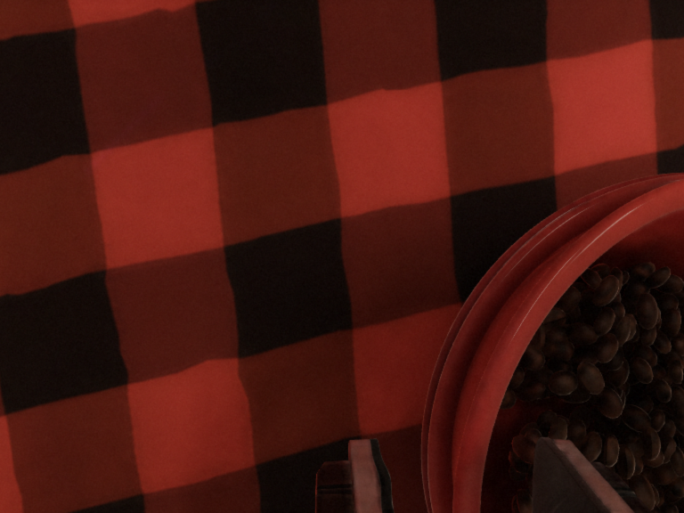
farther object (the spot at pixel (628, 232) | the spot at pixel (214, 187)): spot at pixel (214, 187)
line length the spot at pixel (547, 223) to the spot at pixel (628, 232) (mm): 33
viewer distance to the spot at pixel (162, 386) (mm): 257
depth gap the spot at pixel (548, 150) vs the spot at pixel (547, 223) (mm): 55
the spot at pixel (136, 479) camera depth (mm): 259
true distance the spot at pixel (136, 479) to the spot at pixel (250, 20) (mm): 164
